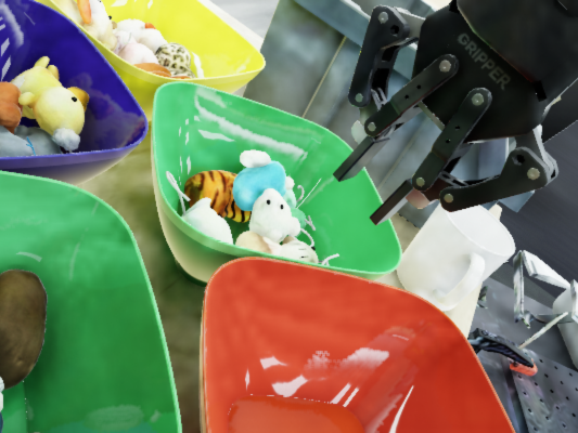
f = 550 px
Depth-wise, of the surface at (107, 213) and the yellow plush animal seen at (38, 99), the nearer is the surface at (107, 213).
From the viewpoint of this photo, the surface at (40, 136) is 15.6in away.
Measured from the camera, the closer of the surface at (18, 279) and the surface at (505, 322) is the surface at (18, 279).
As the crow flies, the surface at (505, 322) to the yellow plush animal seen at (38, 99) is 27.1in.
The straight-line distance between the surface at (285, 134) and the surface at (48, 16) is 8.6in.
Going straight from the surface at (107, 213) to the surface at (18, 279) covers 2.2in.
